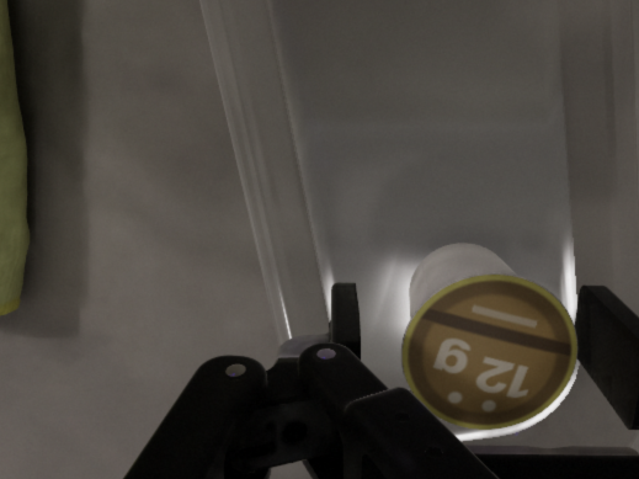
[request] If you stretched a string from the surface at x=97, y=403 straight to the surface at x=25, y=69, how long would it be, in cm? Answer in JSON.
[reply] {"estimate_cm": 12.7}
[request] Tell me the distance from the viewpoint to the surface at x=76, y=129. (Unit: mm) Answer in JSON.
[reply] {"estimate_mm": 192}
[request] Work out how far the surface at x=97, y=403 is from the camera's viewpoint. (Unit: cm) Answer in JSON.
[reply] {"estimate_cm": 22.6}
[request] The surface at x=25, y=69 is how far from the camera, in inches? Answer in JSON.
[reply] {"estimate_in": 7.3}
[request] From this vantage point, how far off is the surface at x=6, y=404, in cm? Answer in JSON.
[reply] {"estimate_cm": 22.8}
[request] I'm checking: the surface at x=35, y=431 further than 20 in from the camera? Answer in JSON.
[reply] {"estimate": false}
